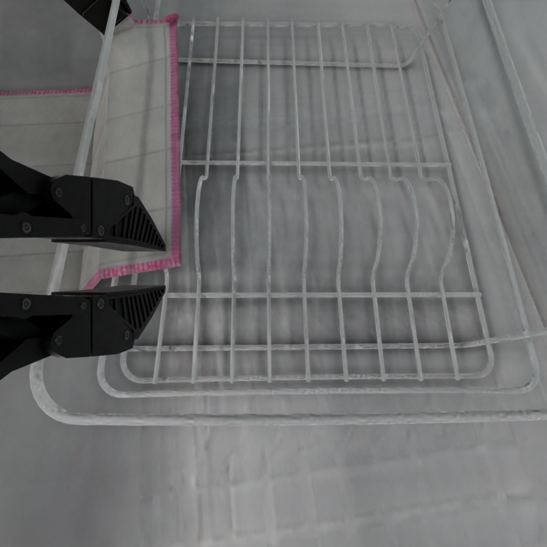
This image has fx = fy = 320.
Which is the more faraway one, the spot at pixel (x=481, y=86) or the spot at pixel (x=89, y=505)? spot at pixel (x=481, y=86)
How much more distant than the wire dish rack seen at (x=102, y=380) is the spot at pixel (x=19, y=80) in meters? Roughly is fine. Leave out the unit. 0.15
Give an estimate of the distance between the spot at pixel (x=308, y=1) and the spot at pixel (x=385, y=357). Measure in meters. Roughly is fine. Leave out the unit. 0.43
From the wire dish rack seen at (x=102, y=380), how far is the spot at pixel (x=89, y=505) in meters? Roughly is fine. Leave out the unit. 0.10
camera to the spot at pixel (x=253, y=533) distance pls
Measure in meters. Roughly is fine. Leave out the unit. 0.22
